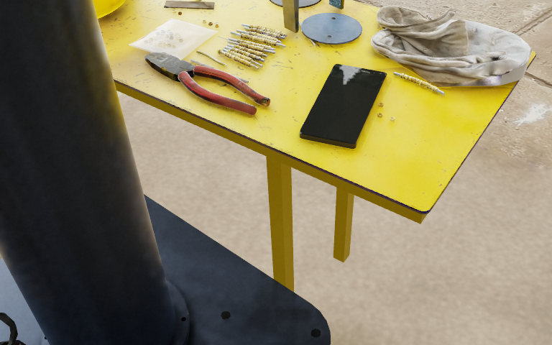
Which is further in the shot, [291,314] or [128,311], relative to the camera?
[291,314]

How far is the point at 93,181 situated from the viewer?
53.4 centimetres

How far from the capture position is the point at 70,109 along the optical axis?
1.577ft

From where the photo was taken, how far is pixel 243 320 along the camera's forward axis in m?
0.804

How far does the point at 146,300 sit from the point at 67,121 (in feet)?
0.889

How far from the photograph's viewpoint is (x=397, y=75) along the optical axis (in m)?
0.770

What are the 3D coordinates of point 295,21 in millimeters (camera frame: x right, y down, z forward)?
(27, -209, 837)

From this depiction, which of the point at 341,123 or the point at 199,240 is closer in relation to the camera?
the point at 341,123

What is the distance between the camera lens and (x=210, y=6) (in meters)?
0.924

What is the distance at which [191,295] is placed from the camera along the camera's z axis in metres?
0.837

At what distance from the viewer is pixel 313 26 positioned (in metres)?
0.863

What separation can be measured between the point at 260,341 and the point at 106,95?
40.7 centimetres

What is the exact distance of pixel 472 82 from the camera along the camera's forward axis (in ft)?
2.455

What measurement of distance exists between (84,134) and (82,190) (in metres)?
0.055

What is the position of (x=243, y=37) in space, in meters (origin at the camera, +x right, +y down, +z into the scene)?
(-0.046, -0.191, 0.853)

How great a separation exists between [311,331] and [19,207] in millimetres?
420

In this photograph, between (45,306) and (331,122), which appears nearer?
(45,306)
